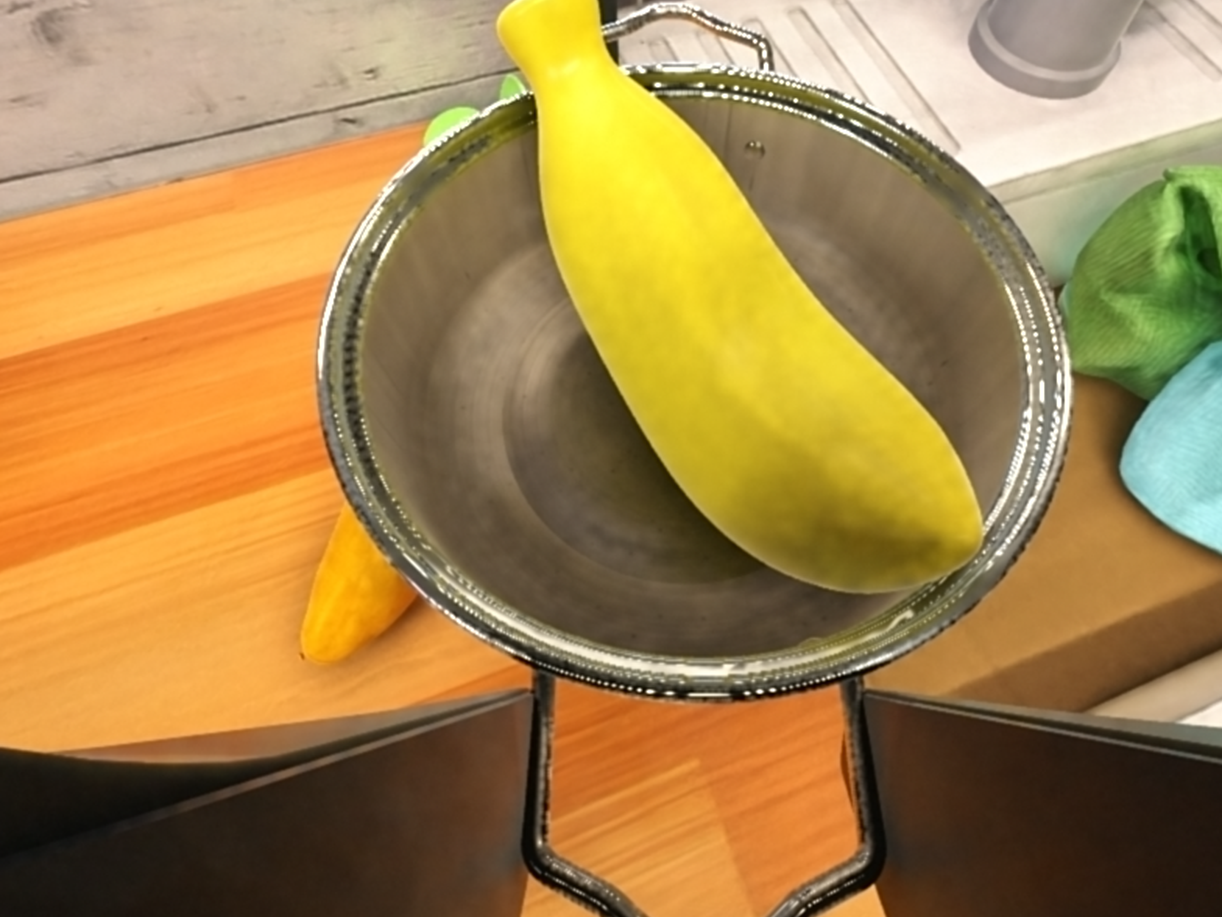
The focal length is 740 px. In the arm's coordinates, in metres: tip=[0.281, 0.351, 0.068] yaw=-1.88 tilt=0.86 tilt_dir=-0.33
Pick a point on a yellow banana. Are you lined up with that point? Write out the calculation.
Yellow banana: pixel (801, 445)
Where the gripper would land if it went straight down: (657, 742)
Gap right in the picture ~ 0.011 m
Gap up in the picture ~ 0.027 m
Picture right, in the arm's axes = (cos(yaw), sin(yaw)) = (cos(-1.88), sin(-1.88)) = (-0.304, -0.953)
Picture up, in the arm's axes = (-sin(yaw), cos(yaw)) = (0.953, -0.304)
Move = gap right * picture right + gap up * picture up = 0.011 * (-0.304, -0.953) + 0.027 * (0.953, -0.304) = (0.022, -0.019) m
New position = tip + move = (0.281, 0.351) + (0.022, -0.019) = (0.303, 0.332) m
Length of the move = sqrt(0.022**2 + (-0.019)**2) = 0.029 m
Lined up (within 0.02 m)? 0.029 >= 0.02, so no
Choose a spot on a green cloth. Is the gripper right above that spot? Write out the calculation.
Green cloth: pixel (1188, 292)
Where the gripper would land if it went straight down: (657, 742)
Gap right in the picture ~ 0.187 m
Gap up in the picture ~ 0.138 m
Picture right, in the arm's axes = (cos(yaw), sin(yaw)) = (cos(-1.88), sin(-1.88)) = (-0.304, -0.953)
Picture up, in the arm's axes = (-sin(yaw), cos(yaw)) = (0.953, -0.304)
Move = gap right * picture right + gap up * picture up = 0.187 * (-0.304, -0.953) + 0.138 * (0.953, -0.304) = (0.075, -0.220) m
New position = tip + move = (0.281, 0.351) + (0.075, -0.220) = (0.356, 0.131) m
Length of the move = sqrt(0.075**2 + (-0.220)**2) = 0.232 m
Lined up (within 0.02 m)? 0.232 >= 0.02, so no
